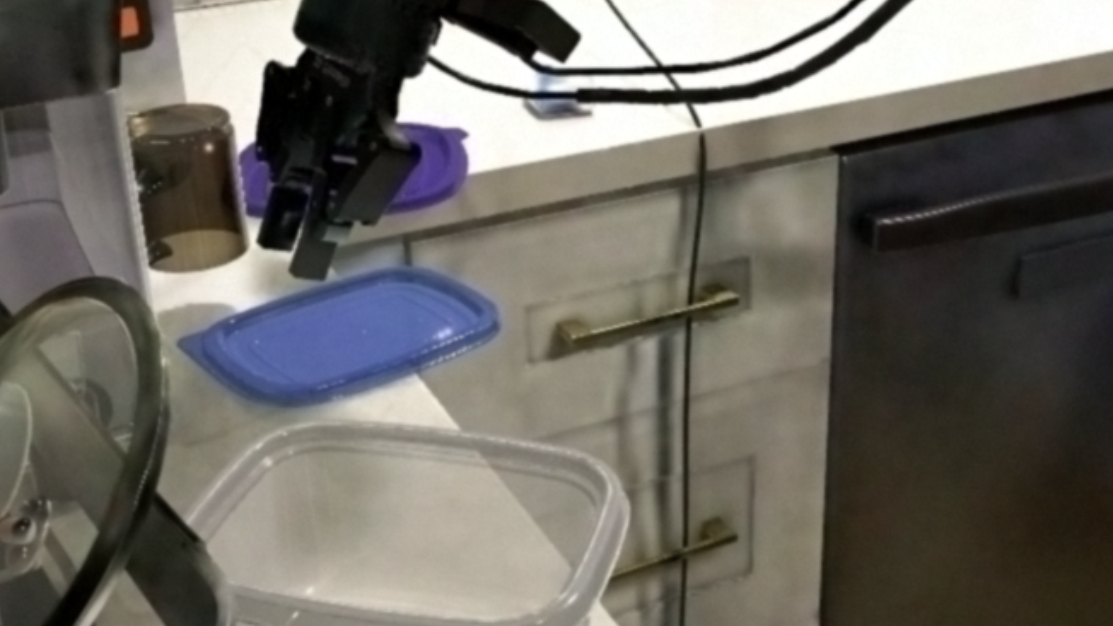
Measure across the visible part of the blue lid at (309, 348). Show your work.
Physical span ≈ 16.0 cm
Endpoints: (215, 380), (479, 292)
Span in pixels = √((479 − 215)² + (380 − 292)²) = 278 px
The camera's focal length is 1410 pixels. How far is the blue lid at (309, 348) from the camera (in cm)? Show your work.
Distance = focal length × physical span ÷ span in pixels = 1410 × 16.0 ÷ 278 = 81.2 cm
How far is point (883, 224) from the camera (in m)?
1.169
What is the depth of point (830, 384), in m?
1.245
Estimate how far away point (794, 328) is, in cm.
120.1
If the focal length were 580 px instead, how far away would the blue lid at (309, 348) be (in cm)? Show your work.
Distance = focal length × physical span ÷ span in pixels = 580 × 16.0 ÷ 278 = 33.4 cm
